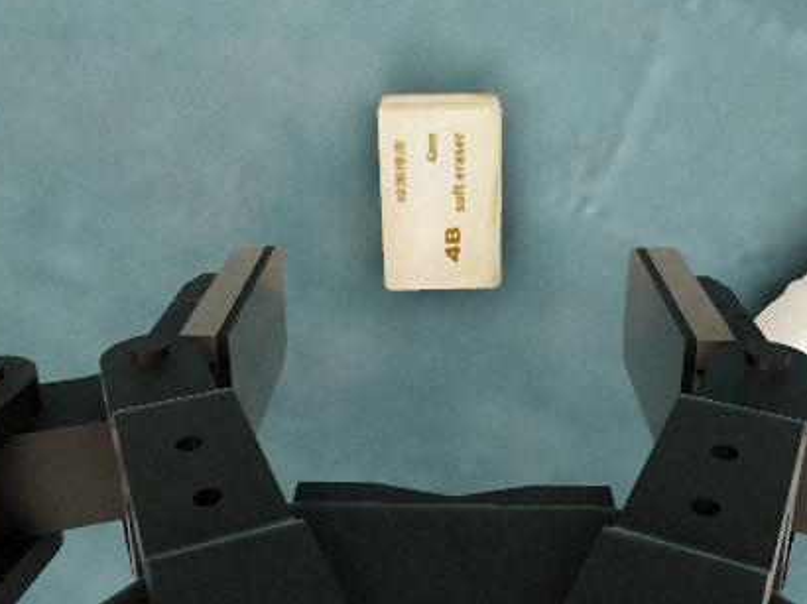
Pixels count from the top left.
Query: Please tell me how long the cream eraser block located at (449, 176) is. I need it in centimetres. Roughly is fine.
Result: 4 cm.
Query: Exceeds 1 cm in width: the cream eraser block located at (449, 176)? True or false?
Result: True.
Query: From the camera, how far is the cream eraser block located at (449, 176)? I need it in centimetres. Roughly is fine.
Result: 21 cm.
